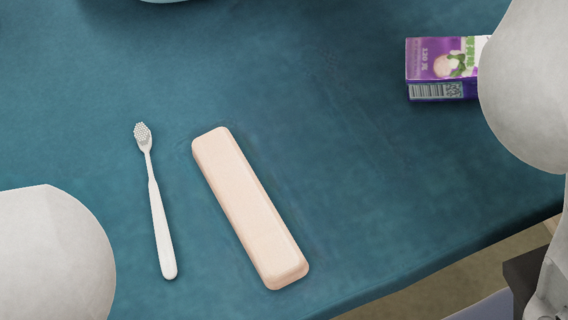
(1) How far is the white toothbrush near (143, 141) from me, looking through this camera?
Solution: 1169 millimetres
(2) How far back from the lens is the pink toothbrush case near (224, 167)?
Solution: 1127 millimetres
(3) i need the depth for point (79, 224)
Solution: 667 millimetres
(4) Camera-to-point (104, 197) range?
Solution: 1151 millimetres
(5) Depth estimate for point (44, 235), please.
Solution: 650 millimetres
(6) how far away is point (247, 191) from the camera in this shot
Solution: 1107 millimetres
